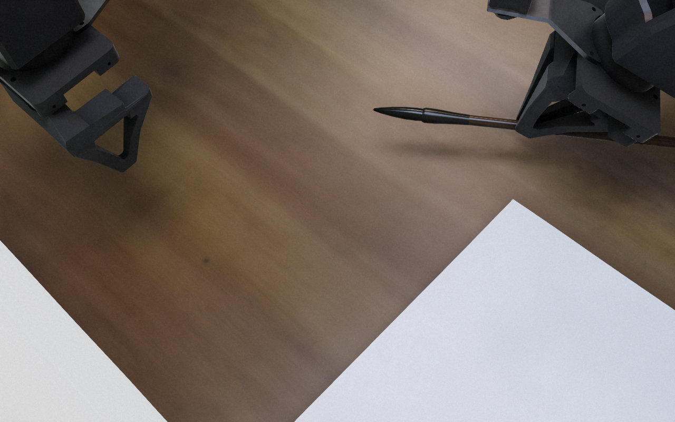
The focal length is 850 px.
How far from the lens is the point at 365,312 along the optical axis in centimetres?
62.5

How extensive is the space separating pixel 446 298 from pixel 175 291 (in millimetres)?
206

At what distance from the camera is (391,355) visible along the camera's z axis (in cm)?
60.3

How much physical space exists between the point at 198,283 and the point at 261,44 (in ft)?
0.803

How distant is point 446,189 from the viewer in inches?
26.48

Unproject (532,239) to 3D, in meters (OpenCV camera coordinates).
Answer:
(0.146, 0.021, 0.638)

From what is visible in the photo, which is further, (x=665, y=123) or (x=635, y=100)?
(x=665, y=123)

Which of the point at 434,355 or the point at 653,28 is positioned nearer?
the point at 653,28

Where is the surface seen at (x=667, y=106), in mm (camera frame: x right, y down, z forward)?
(267, -85, 690)

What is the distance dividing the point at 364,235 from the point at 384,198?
0.121 ft

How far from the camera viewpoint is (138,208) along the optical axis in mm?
698

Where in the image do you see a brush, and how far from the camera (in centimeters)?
[490, 122], 63.3 centimeters

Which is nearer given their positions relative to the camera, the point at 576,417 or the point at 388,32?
the point at 576,417

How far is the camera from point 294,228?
0.670 m

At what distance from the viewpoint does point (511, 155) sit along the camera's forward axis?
68.2 centimetres

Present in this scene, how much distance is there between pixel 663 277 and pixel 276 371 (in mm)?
286

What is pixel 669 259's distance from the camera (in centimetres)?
61.9

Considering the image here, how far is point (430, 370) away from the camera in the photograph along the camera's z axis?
0.593 metres
